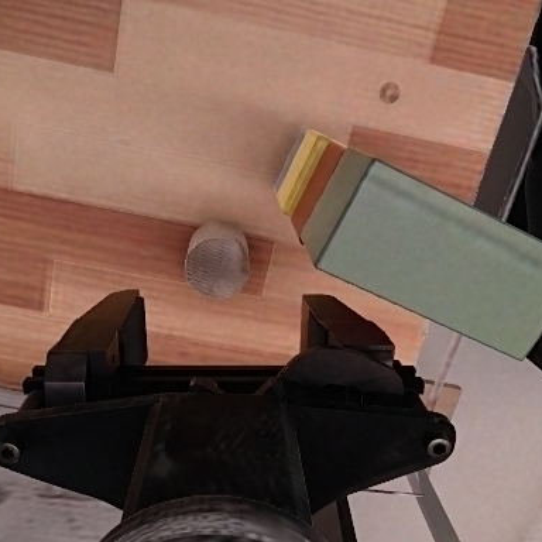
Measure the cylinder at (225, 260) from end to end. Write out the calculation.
True size ≈ 2.8 cm
Edge pixels: (184, 260), (249, 260)
Size in pixels = 249 - 184 = 65 px
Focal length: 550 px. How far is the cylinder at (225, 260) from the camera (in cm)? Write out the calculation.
Distance = focal length × true size / size in pixels = 550 × 2.8 / 65 = 23.7 cm
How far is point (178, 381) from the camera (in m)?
0.135
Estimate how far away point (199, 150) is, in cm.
24.8
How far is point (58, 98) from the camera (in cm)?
24.0
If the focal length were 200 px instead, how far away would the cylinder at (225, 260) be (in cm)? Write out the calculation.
Distance = focal length × true size / size in pixels = 200 × 2.8 / 65 = 8.6 cm
